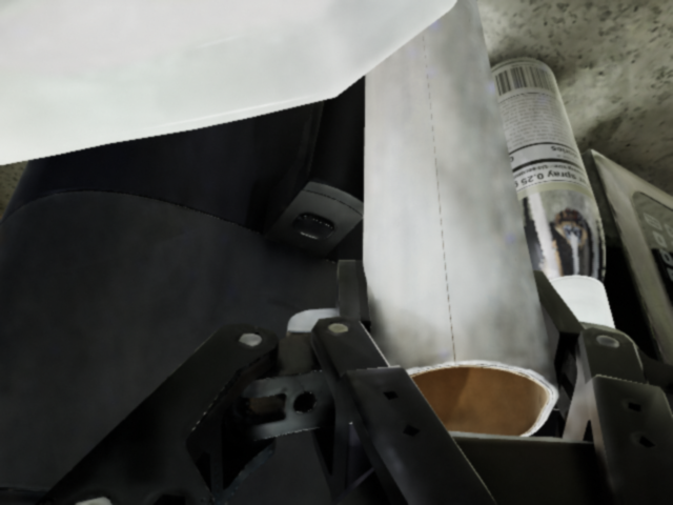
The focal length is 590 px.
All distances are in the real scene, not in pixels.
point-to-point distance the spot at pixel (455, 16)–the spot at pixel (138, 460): 0.181 m.
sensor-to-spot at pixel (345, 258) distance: 0.305 m.
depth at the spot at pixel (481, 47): 0.201 m.
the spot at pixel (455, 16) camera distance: 0.207 m.
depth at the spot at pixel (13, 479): 0.190 m.
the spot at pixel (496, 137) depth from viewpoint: 0.170 m.
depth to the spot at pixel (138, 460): 0.086 m.
